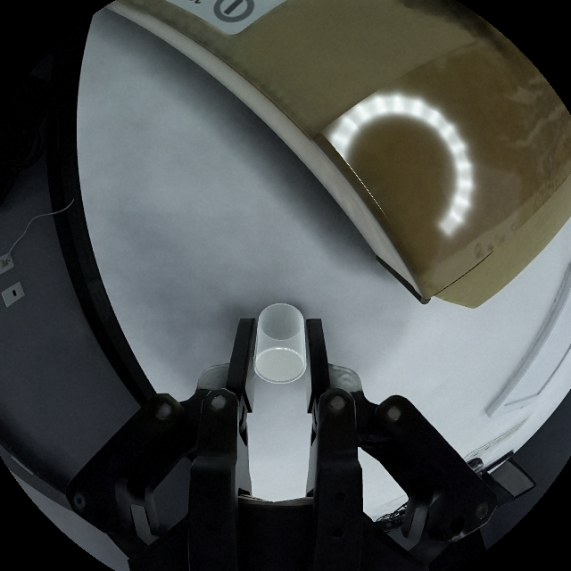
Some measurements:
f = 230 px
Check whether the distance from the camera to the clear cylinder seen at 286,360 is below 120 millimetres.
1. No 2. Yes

2. Yes

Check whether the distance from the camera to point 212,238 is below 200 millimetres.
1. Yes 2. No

1. Yes

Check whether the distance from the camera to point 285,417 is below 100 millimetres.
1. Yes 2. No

2. No

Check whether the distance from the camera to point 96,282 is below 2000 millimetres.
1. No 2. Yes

2. Yes

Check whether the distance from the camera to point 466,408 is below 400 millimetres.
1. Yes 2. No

1. Yes

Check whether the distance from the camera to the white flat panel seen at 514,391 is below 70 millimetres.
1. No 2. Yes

1. No

